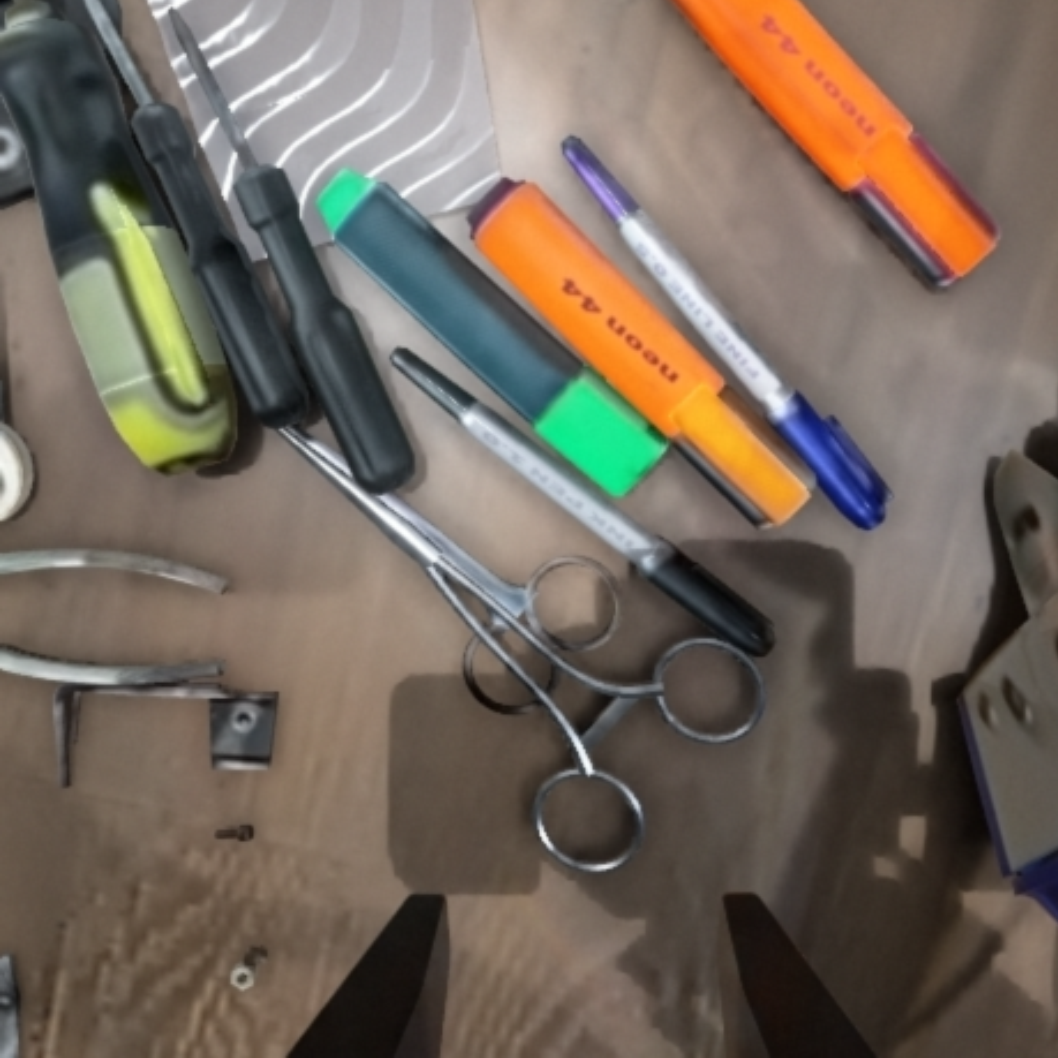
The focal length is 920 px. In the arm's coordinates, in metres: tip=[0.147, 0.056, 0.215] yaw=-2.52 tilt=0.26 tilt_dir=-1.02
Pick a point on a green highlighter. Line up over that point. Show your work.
Green highlighter: pixel (605, 448)
Spot straight below the gripper: (577, 584)
Gap right in the picture: about 0.008 m
Gap up in the picture: about 0.042 m
Picture right, in the arm's axes = (cos(yaw), sin(yaw)) = (cos(-2.52), sin(-2.52)) = (-0.813, -0.582)
Picture up, in the arm's axes = (-sin(yaw), cos(yaw)) = (0.582, -0.813)
Move = gap right * picture right + gap up * picture up = 0.008 * (-0.813, -0.582) + 0.042 * (0.582, -0.813) = (0.018, -0.039) m
Goal = tip + move = (0.147, 0.056) + (0.018, -0.039) = (0.165, 0.017) m
Distance to move = sqrt(0.018^2 + (-0.039)^2) = 0.043 m
Already lined up (within 0.02 m)? 0.043 >= 0.02, so no
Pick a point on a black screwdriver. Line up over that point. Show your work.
Black screwdriver: pixel (383, 455)
Spot straight below the gripper: (577, 584)
Gap right in the picture: about -0.053 m
Gap up in the picture: about 0.041 m
Picture right, in the arm's axes = (cos(yaw), sin(yaw)) = (cos(-2.52), sin(-2.52)) = (-0.813, -0.582)
Picture up, in the arm's axes = (-sin(yaw), cos(yaw)) = (0.582, -0.813)
Move = gap right * picture right + gap up * picture up = -0.053 * (-0.813, -0.582) + 0.041 * (0.582, -0.813) = (0.067, -0.002) m
Goal = tip + move = (0.147, 0.056) + (0.067, -0.002) = (0.214, 0.054) m
Distance to move = sqrt(0.067^2 + (-0.002)^2) = 0.067 m
Already lined up (within 0.02 m)? 0.067 >= 0.02, so no
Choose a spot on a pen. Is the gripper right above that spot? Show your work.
Pen: pixel (724, 333)
Spot straight below the gripper: (577, 584)
Gap right in the picture: about 0.042 m
Gap up in the picture: about 0.074 m
Picture right, in the arm's axes = (cos(yaw), sin(yaw)) = (cos(-2.52), sin(-2.52)) = (-0.813, -0.582)
Picture up, in the arm's axes = (-sin(yaw), cos(yaw)) = (0.582, -0.813)
Move = gap right * picture right + gap up * picture up = 0.042 * (-0.813, -0.582) + 0.074 * (0.582, -0.813) = (0.009, -0.085) m
Goal = tip + move = (0.147, 0.056) + (0.009, -0.085) = (0.156, -0.029) m
Distance to move = sqrt(0.009^2 + (-0.085)^2) = 0.085 m
Lined up (within 0.02 m)? 0.085 >= 0.02, so no
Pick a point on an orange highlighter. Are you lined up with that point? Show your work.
Orange highlighter: pixel (582, 300)
Spot straight below the gripper: (577, 584)
Gap right in the picture: about 0.001 m
Gap up in the picture: about 0.083 m
Picture right, in the arm's axes = (cos(yaw), sin(yaw)) = (cos(-2.52), sin(-2.52)) = (-0.813, -0.582)
Picture up, in the arm's axes = (-sin(yaw), cos(yaw)) = (0.582, -0.813)
Move = gap right * picture right + gap up * picture up = 0.001 * (-0.813, -0.582) + 0.083 * (0.582, -0.813) = (0.047, -0.068) m
Goal = tip + move = (0.147, 0.056) + (0.047, -0.068) = (0.194, -0.012) m
Distance to move = sqrt(0.047^2 + (-0.068)^2) = 0.083 m
Lined up (within 0.02 m)? 0.083 >= 0.02, so no
